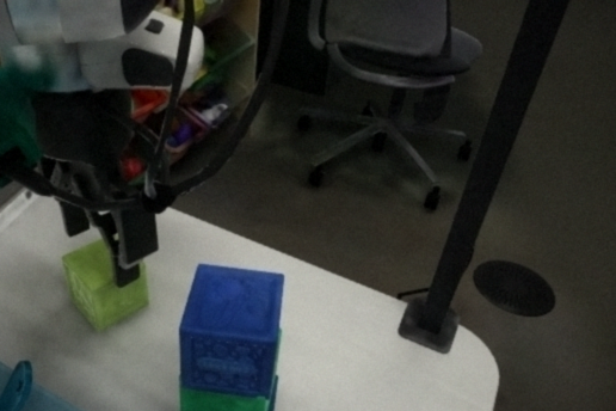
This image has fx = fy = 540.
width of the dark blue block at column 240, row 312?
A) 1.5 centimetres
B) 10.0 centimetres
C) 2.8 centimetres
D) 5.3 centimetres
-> D
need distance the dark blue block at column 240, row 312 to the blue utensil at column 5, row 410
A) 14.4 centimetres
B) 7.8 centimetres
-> A
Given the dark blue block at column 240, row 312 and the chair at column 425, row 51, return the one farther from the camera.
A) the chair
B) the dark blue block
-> A
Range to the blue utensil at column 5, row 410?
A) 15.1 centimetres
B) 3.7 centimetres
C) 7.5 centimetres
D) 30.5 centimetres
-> D
